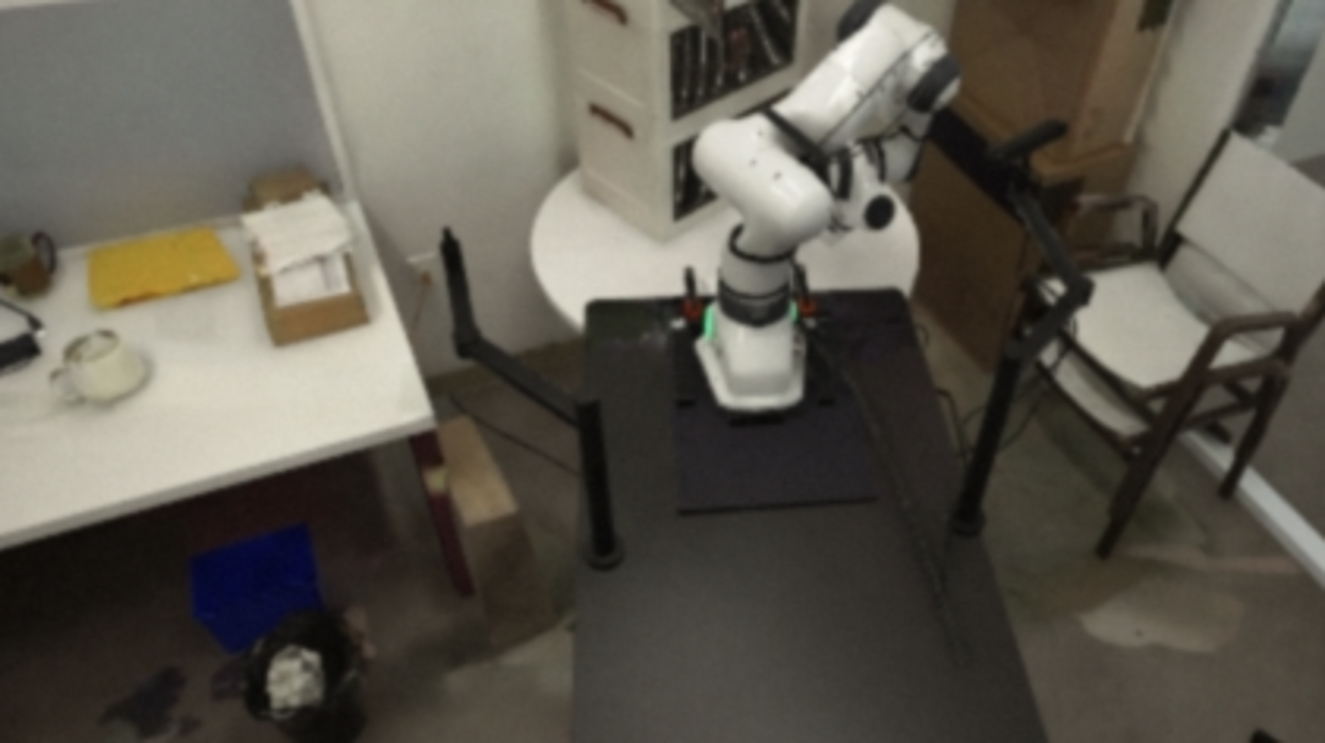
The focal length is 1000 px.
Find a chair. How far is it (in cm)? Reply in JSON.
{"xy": [1244, 181], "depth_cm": 248.7}
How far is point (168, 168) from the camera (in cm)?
212.0
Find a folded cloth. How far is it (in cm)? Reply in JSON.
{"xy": [306, 237], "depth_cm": 209.8}
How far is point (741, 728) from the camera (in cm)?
126.1
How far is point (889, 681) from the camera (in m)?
1.319
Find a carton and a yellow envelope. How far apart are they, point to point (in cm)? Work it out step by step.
Carton: at (486, 511), depth ≈ 207.6 cm
Yellow envelope: at (190, 253), depth ≈ 215.5 cm
Offset in the image plane ≈ 85.7 cm
Depth offset = 215.5 − 207.6 = 7.9 cm
Straight-line distance = √(offset in the image plane² + depth offset²) = √(85.7² + 7.9²) = 86.1 cm
